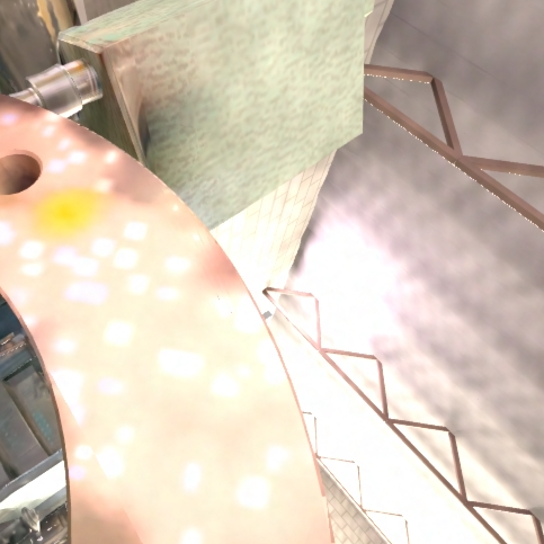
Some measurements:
Q: Is point (30, 46) at a shallower depth than point (310, 502)? Return JSON.
A: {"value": false}
Q: From the camera's point of view, is the pinkish flange ring at (107, 284) more than 9 in away? Return JSON.
A: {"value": false}
Q: What's the depth to point (296, 523)? [inches] Return JSON.
A: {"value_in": 3.0}
Q: Camera-to-point (52, 183) range? [inches] Return JSON.
A: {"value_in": 4.2}
Q: Looking at this photo, what's the depth of point (265, 377)? [inches] Return JSON.
A: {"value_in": 3.5}
